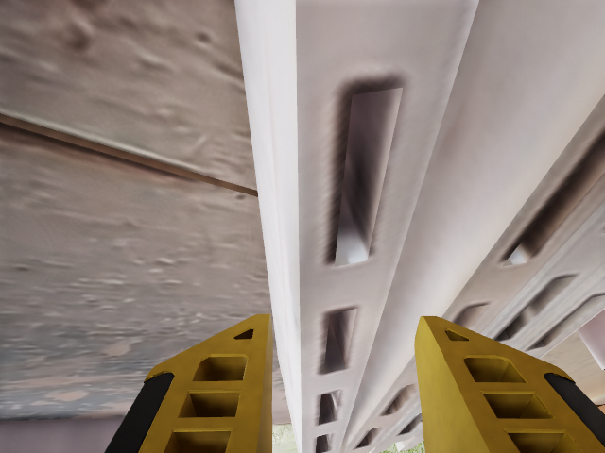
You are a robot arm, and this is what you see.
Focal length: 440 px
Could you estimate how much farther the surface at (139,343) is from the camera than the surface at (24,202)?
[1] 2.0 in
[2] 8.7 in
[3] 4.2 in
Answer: [3]
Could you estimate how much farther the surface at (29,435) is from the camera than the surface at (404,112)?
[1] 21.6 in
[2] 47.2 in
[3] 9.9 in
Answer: [3]
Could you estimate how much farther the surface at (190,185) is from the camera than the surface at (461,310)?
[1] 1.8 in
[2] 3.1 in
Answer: [1]
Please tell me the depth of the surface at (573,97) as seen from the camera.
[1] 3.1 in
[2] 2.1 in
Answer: [1]
